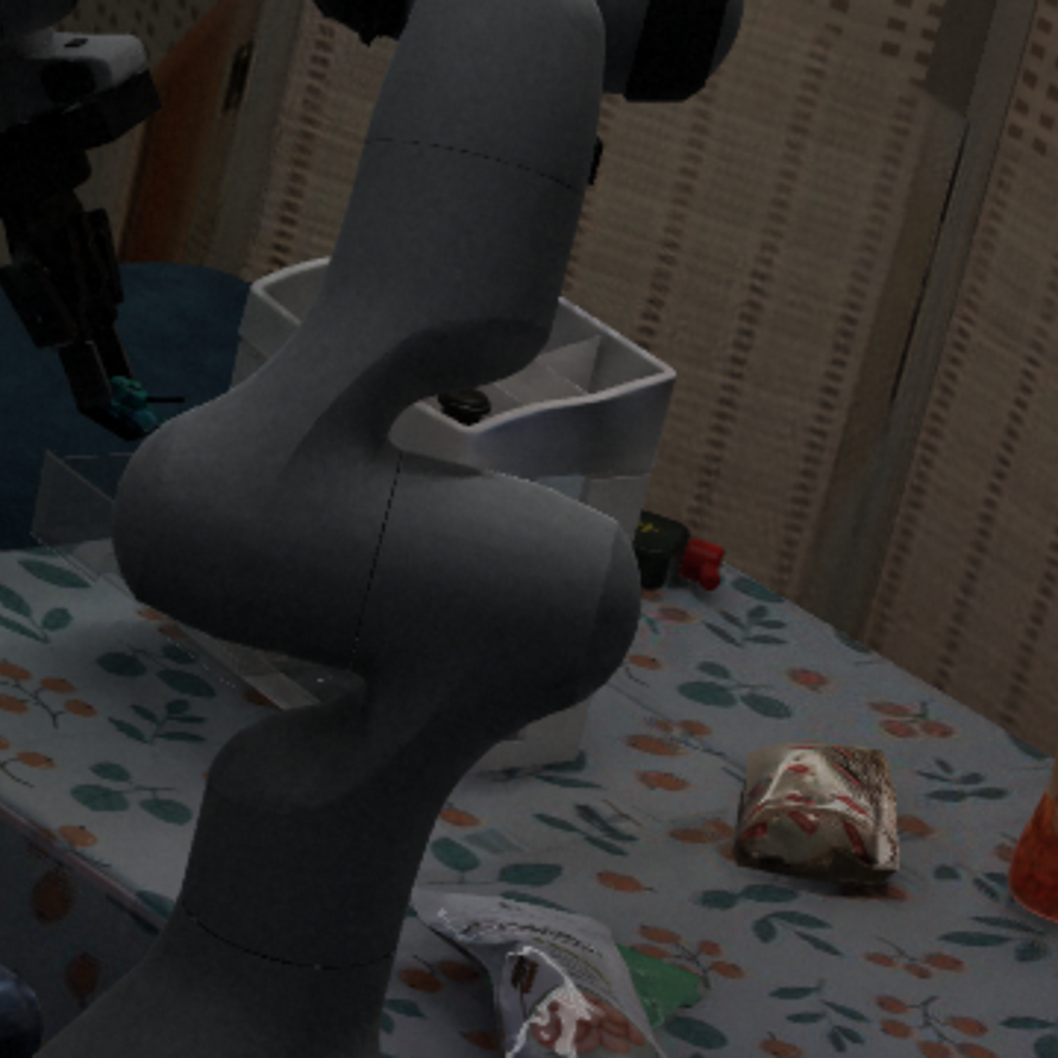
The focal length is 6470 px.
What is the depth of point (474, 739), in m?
3.096
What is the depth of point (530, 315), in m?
3.091
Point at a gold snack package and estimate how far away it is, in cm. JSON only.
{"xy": [809, 830], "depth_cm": 371.5}
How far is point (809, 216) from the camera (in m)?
4.360
